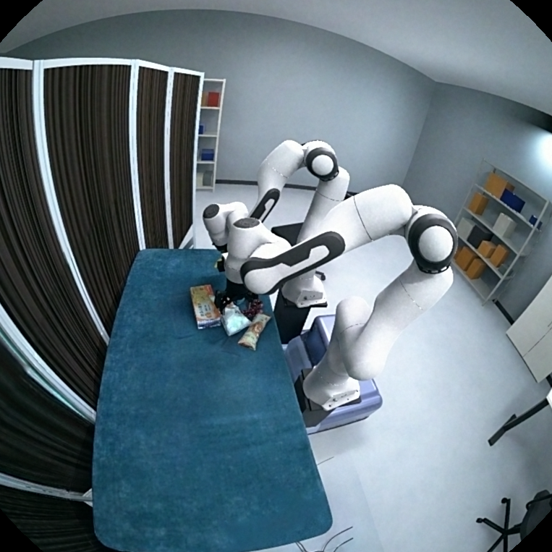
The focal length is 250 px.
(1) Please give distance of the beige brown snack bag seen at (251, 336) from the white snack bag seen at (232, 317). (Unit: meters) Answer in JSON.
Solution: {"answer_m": 0.111}
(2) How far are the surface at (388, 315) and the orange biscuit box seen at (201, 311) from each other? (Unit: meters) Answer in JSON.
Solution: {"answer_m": 0.728}
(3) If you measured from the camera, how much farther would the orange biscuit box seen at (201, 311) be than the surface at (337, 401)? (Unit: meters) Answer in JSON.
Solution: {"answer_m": 0.179}
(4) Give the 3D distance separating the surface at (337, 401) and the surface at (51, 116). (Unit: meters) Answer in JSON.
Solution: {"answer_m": 1.401}
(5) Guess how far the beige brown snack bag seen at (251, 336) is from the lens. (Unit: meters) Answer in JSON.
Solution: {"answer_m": 0.960}
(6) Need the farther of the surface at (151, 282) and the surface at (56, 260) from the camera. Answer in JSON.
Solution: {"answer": "surface at (151, 282)"}
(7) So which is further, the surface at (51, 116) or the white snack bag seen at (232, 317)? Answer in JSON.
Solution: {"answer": "white snack bag seen at (232, 317)"}
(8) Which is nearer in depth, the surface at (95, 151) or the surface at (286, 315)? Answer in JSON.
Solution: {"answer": "surface at (95, 151)"}
